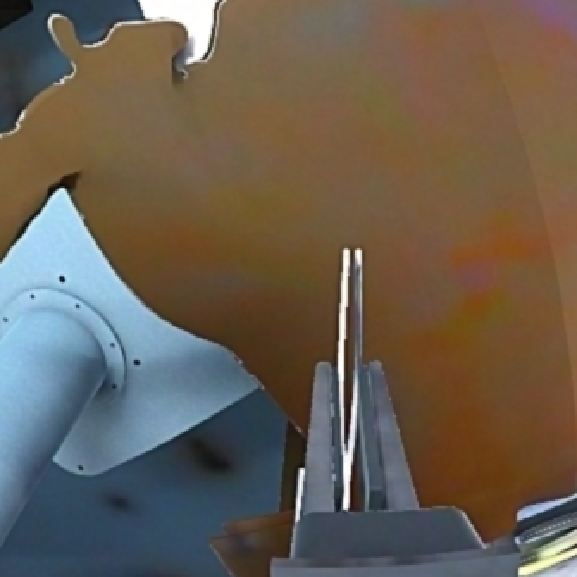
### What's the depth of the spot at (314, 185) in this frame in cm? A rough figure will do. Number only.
31

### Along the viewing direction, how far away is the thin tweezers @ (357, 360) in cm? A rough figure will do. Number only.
16

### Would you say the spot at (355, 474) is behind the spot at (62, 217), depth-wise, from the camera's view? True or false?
false

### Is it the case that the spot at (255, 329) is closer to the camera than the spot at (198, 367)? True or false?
true

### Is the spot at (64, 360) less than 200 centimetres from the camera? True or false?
true

